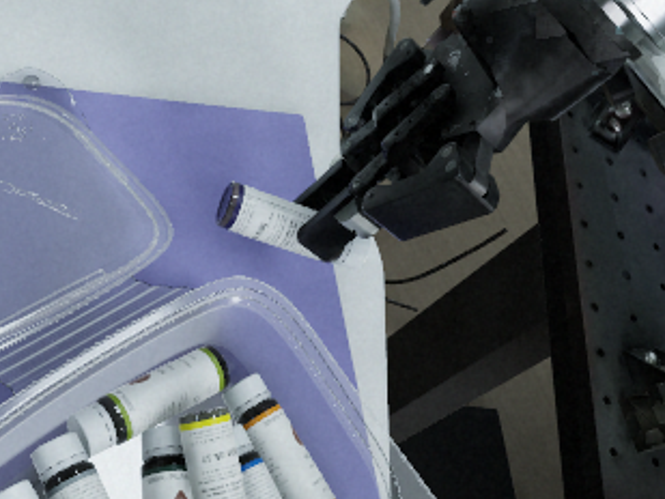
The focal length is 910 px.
camera depth of the white bottle at 267,218 - 44.5 cm
farther from viewpoint the point at 502,321 vs the point at 403,74 - the point at 502,321
camera range to the point at 190,465 - 41.1 cm
distant one of the point at 345,306, the point at 356,224 - the point at 345,306
closest between the point at 459,140 and the point at 579,386 - the point at 459,140
the point at 356,224 distance from the white bottle at 267,218 - 4.6 cm
